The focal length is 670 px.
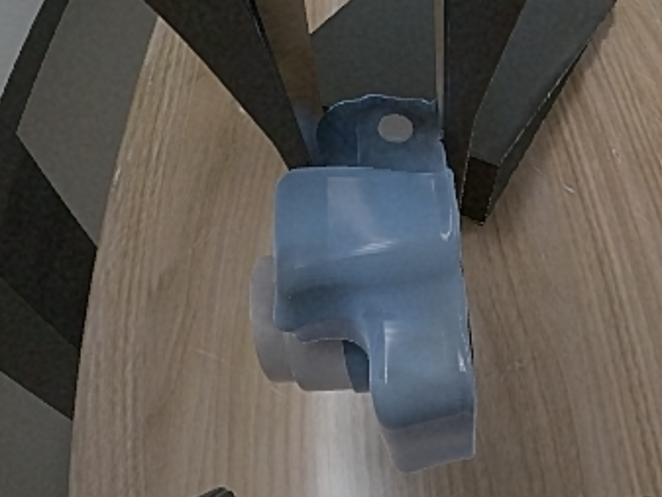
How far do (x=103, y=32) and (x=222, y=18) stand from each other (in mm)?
1927

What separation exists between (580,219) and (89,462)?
0.24 metres

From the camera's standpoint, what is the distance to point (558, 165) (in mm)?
308

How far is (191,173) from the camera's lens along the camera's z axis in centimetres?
33.5

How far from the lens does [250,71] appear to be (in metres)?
0.13

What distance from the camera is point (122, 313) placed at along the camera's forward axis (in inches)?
11.75

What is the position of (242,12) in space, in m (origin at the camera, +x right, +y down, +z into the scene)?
(-0.017, -0.042, 0.115)

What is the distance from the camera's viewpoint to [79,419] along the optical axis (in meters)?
0.28

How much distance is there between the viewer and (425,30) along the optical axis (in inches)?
13.03

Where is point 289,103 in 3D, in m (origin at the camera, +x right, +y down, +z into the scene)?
(-0.009, -0.030, 0.137)

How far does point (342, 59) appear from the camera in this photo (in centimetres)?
31.8

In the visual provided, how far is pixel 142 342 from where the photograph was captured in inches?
11.39

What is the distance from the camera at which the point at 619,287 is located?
27.0 centimetres

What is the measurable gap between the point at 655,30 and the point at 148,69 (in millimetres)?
302

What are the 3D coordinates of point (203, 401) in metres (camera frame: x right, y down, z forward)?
(-0.054, 0.062, 0.271)
